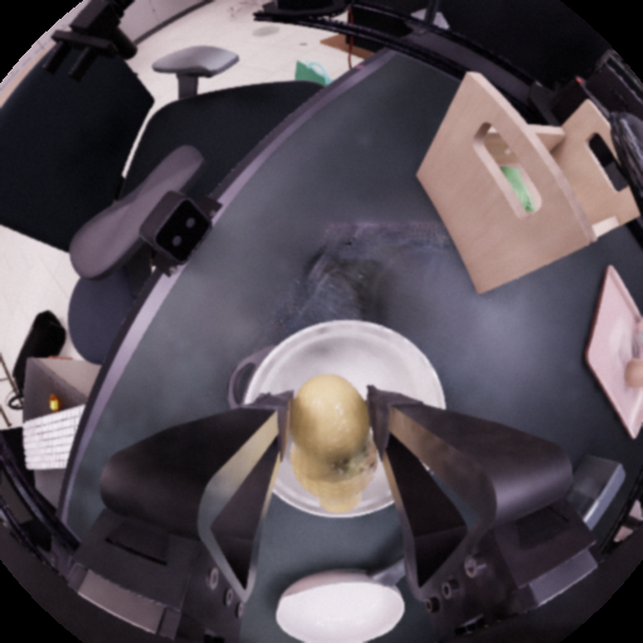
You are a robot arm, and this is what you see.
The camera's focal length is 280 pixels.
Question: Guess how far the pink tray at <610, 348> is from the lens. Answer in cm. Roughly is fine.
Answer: 21

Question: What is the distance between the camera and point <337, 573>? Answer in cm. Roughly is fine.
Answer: 16

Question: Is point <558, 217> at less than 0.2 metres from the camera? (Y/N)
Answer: Y

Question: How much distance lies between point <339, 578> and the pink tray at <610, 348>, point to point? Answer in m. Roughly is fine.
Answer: 0.39

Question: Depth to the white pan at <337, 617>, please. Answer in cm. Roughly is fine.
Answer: 17

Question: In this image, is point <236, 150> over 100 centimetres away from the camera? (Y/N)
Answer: N

